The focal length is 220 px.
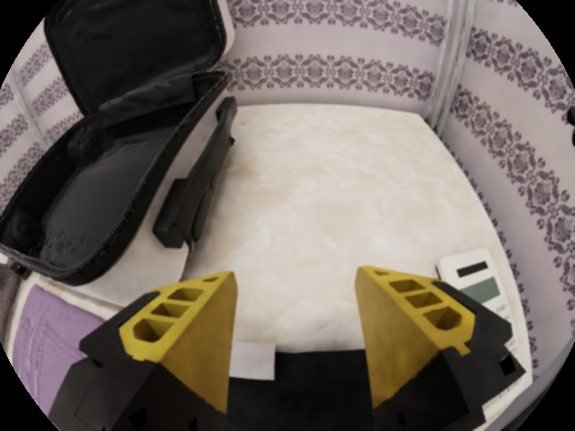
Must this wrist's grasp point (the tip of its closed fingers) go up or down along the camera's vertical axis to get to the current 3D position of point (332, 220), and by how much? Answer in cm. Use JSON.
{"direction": "up", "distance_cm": 2.3}

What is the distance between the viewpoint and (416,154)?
0.287 metres

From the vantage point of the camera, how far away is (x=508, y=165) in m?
0.205

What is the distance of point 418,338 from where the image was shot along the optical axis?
0.041 meters

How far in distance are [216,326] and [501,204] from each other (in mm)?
406

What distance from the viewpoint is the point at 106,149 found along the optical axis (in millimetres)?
330

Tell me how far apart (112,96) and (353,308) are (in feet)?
1.724

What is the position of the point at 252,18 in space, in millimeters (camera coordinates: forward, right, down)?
(270, -63, -353)

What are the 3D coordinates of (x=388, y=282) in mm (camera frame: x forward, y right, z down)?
(69, 36, 24)

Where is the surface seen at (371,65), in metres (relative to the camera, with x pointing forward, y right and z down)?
(0.329, 0.163, -0.291)

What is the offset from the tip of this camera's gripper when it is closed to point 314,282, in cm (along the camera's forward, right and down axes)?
(8.2, 1.9, 2.9)

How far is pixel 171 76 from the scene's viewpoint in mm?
267

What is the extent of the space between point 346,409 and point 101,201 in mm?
362

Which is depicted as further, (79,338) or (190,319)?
(79,338)

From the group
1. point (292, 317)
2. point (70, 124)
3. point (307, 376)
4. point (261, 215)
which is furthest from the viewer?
point (70, 124)

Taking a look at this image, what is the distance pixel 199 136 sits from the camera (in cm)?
18.9

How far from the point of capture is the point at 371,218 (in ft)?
0.710

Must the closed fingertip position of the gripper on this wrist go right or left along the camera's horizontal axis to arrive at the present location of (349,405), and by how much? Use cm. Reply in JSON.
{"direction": "right", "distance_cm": 3.7}

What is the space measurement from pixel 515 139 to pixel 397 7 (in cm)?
30.1

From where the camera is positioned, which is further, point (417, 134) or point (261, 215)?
point (417, 134)

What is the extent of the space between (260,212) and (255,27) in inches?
13.50

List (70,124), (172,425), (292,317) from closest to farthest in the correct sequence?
(172,425) < (292,317) < (70,124)

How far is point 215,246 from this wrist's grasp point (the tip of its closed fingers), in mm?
132

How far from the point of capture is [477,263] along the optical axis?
0.159m

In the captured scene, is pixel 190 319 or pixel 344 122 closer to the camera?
pixel 190 319

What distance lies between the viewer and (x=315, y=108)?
0.385 metres

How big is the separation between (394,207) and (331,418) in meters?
0.213
